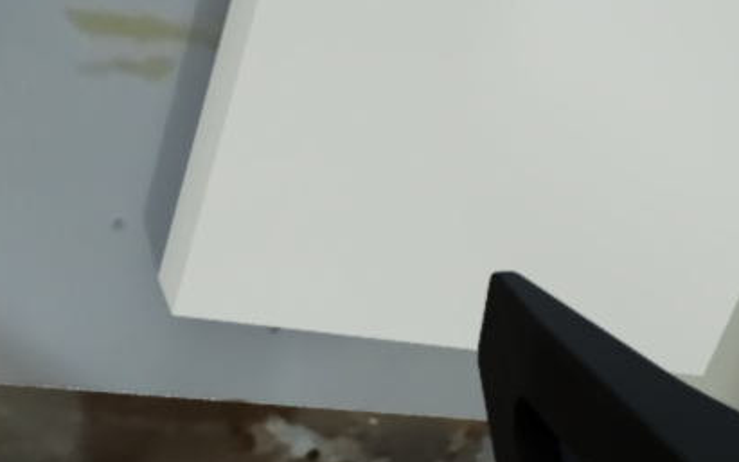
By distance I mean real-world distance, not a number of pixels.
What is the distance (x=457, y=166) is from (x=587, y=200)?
3.4 cm

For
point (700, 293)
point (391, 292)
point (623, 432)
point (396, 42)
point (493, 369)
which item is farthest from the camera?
point (700, 293)

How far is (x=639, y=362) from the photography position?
89 millimetres

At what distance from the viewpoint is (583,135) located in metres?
0.21

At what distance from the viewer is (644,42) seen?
20.5cm

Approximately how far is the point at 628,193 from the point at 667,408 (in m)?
0.14

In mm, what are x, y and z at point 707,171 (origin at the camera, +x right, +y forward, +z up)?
(75, 226, 14)

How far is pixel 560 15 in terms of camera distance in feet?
0.64

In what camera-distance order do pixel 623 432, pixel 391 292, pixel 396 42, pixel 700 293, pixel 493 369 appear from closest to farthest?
pixel 623 432, pixel 493 369, pixel 396 42, pixel 391 292, pixel 700 293

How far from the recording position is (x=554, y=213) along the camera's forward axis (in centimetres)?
21.5

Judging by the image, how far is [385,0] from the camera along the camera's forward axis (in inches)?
7.06

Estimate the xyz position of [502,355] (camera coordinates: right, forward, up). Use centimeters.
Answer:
(1.5, 11.2, -1.4)

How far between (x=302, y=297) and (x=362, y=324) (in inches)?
0.63

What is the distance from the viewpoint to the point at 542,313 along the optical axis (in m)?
0.10

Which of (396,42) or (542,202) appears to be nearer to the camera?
(396,42)

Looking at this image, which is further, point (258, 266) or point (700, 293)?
point (700, 293)

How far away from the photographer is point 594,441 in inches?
3.45

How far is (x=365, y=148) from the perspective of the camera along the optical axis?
19.1cm

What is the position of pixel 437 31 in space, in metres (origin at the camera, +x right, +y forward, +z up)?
(0.013, 0.186, 0.038)

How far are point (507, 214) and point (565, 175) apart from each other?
1.5 cm

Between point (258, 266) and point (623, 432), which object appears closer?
point (623, 432)

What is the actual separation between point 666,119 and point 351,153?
72mm

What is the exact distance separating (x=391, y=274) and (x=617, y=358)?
0.383 ft
